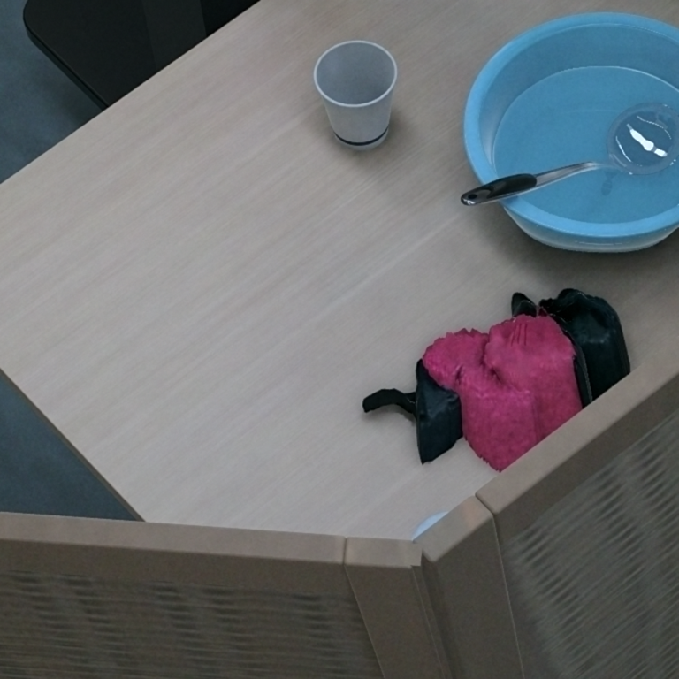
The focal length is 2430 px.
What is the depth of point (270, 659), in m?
1.144
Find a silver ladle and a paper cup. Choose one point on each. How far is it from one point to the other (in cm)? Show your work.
Silver ladle: at (514, 184), depth ≈ 220.1 cm
Paper cup: at (350, 86), depth ≈ 237.8 cm
Offset across the image ≈ 18.2 cm
Depth offset = 237.8 − 220.1 = 17.7 cm
Distance = √(offset across the image² + depth offset²) = √(18.2² + 17.7²) = 25.4 cm
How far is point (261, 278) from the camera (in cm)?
230.3
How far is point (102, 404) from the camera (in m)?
2.242
